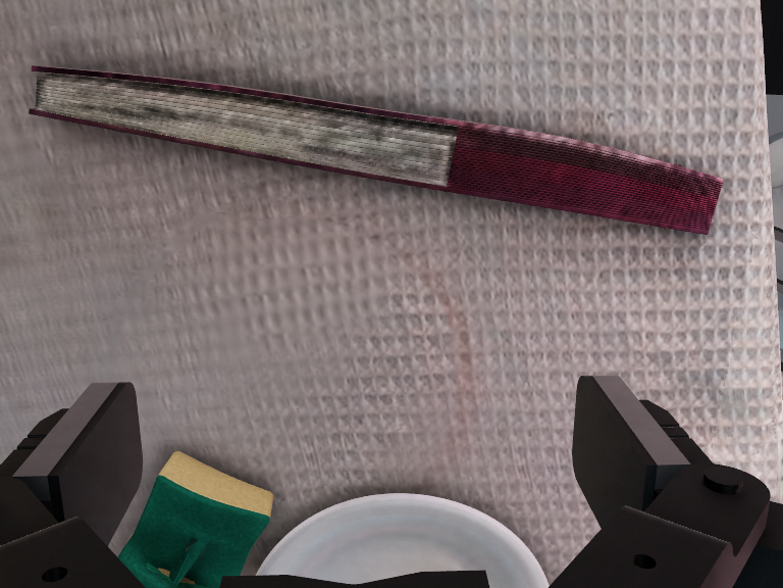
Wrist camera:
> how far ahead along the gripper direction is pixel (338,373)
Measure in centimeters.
23.1 cm
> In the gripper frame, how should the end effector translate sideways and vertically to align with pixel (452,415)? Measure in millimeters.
47 mm to the right, then 114 mm down
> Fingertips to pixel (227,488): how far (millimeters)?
269 mm
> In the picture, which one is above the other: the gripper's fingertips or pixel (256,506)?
the gripper's fingertips
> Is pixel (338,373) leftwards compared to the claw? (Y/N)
Y
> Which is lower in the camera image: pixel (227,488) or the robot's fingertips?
pixel (227,488)
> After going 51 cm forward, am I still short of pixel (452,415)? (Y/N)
N
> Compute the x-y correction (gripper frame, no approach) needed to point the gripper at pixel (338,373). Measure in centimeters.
1.3 cm to the left, then 8.9 cm down
